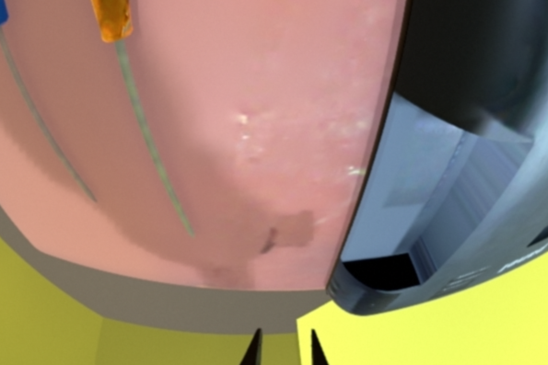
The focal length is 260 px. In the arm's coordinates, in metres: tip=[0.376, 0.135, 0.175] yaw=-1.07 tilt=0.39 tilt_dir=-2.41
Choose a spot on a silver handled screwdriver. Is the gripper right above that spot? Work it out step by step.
Silver handled screwdriver: at (53, 145)
Where the gripper would land: (278, 206)
Gap right in the image ≈ -0.130 m
Gap up in the image ≈ 0.062 m
Image right, in the arm's axes = (cos(yaw), sin(yaw)) = (cos(-1.07), sin(-1.07)) = (0.480, -0.877)
Image up, in the arm's axes = (-sin(yaw), cos(yaw)) = (0.877, 0.480)
Move = gap right × image right + gap up × image up = -0.130 × (0.480, -0.877) + 0.062 × (0.877, 0.480) = (-0.008, 0.144) m
Goal = tip + move = (0.376, 0.135) + (-0.008, 0.144) = (0.368, 0.279) m
Distance to move = √((-0.008)² + 0.144²) = 0.144 m
Lined up (within 0.02 m)? 0.144 ≥ 0.02, so no
